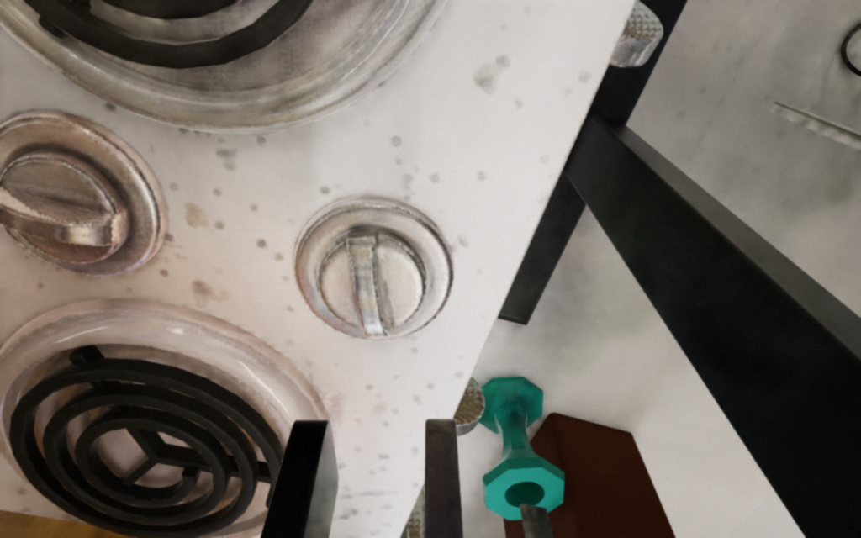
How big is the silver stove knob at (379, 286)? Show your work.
Real size ≈ 3.6 cm
Opposite edges: (333, 240), (411, 318)
Apparent size = √((411 − 333)² + (318 − 240)²) = 110 px
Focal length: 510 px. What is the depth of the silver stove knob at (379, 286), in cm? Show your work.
Distance from the camera = focal length × real size ÷ apparent size = 510 × 3.6 ÷ 110 = 16.7 cm
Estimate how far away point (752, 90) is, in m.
0.69
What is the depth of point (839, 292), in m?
0.86
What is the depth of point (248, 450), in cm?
19.9
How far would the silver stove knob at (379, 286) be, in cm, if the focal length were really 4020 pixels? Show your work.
Distance from the camera = focal length × real size ÷ apparent size = 4020 × 3.6 ÷ 110 = 131.6 cm
